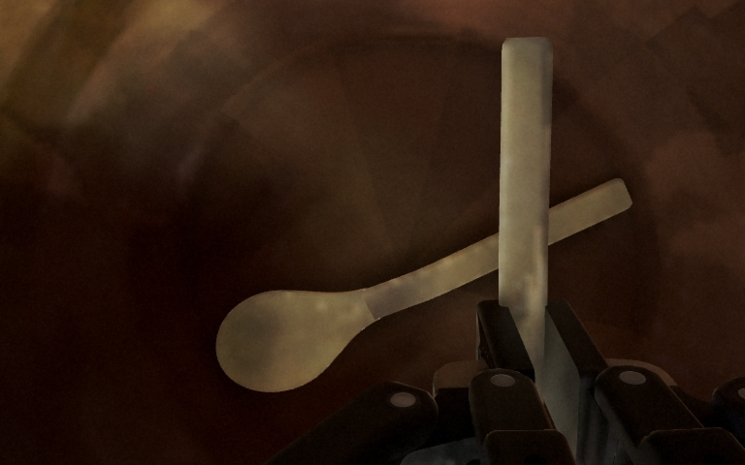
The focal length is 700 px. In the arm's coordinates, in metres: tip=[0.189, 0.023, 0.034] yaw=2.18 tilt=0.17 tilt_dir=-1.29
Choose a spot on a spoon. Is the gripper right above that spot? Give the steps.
Spoon: at (254, 347)
Where the gripper would land: (512, 268)
Offset right in the image ≈ -0.089 m
Offset up in the image ≈ -0.031 m
Image right, in the arm's axes = (cos(yaw), sin(yaw)) = (cos(2.18), sin(2.18)) = (-0.572, 0.820)
Image up, in the arm's axes = (-sin(yaw), cos(yaw)) = (-0.820, -0.572)
Move = offset right · image right + offset up · image up = -0.089 · (-0.572, 0.820) + (-0.031) · (-0.820, -0.572) = (0.076, -0.055) m
Target = tip + move = (0.189, 0.023) + (0.076, -0.055) = (0.265, -0.032) m
Length of the move = √(0.076² + (-0.055)²) = 0.094 m
Lined up (within 0.02 m)? 0.094 ≥ 0.02, so no
